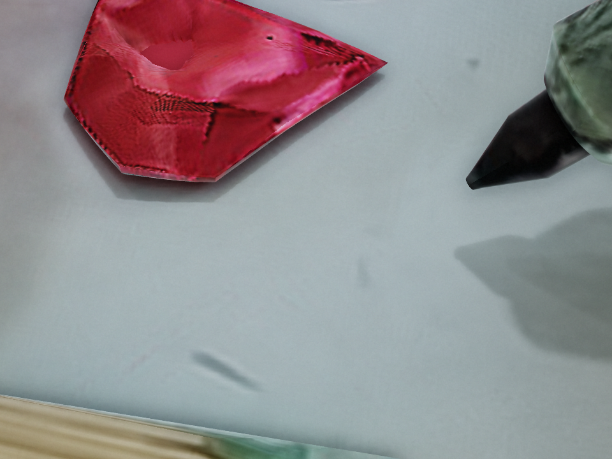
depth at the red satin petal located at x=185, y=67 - 26.2 centimeters
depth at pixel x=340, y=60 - 26.3 centimeters
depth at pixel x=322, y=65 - 26.1 centimeters
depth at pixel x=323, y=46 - 26.5 centimeters
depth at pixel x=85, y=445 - 20.0 centimeters
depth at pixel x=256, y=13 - 26.9 centimeters
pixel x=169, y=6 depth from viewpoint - 26.7 centimeters
